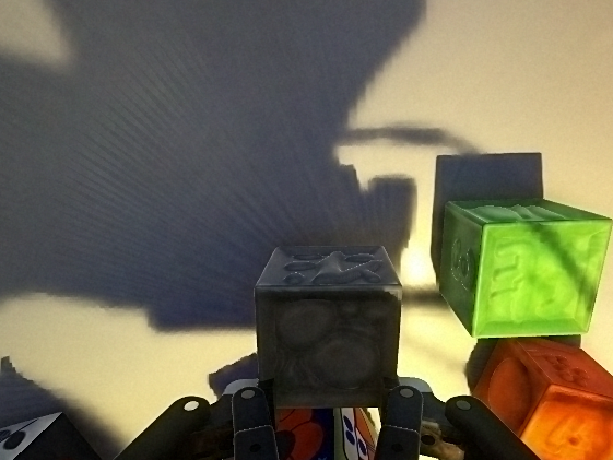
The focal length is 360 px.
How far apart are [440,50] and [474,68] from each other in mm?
19

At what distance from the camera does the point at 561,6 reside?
171 millimetres

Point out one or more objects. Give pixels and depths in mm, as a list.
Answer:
- green cube (555, 257): 148 mm
- gray cube (321, 346): 136 mm

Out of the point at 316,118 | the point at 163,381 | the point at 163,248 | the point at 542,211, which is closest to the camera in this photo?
the point at 542,211

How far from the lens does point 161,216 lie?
21.3cm

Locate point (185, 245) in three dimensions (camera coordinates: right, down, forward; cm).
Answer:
(-6.9, 1.0, 21.6)

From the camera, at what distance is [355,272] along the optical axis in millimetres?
145

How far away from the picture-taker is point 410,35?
0.591 ft

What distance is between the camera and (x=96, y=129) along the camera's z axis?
0.205 metres

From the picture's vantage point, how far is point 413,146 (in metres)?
0.192

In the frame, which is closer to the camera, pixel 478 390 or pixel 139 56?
pixel 139 56

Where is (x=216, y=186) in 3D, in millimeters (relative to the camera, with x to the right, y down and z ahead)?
(-48, -23, 206)

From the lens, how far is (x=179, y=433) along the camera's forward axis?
0.113m

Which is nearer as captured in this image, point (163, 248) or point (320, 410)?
point (320, 410)

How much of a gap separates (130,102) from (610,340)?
1.010ft

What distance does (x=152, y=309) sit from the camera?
22.9 centimetres

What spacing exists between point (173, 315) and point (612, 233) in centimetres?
26.1

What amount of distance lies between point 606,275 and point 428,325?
0.107 meters
